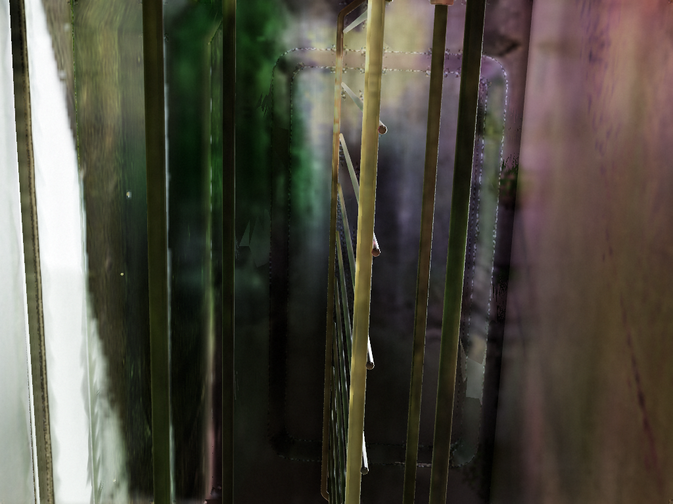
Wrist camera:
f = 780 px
At what distance from the camera does point (45, 391) appear in cm? -> Approx. 18.5 cm.
whats closer to the camera point (358, 159) or point (641, 483) -> Point (641, 483).
What distance is point (436, 39) from the camera at in cm? -> Approx. 36.5 cm.
